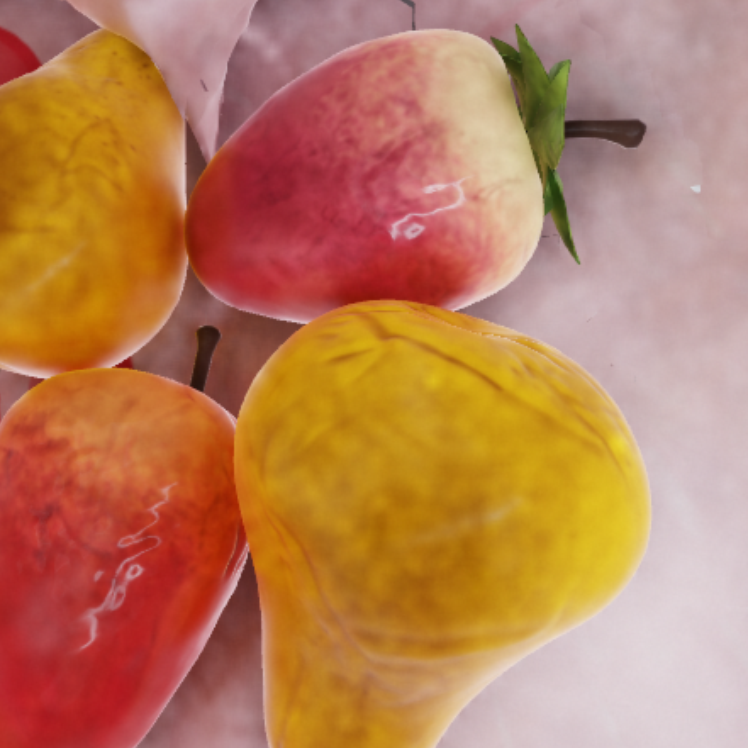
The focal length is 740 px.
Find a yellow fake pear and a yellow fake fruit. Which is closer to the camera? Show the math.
Yellow fake pear: pixel (38, 202), depth ≈ 13.3 cm
Yellow fake fruit: pixel (372, 543), depth ≈ 9.2 cm
Comparison: 9.2 < 13.3
Answer: yellow fake fruit
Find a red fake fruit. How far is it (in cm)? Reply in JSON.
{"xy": [143, 460], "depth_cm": 12.2}
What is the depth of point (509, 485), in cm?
9.0
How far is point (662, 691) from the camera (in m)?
0.13
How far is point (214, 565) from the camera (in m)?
0.13
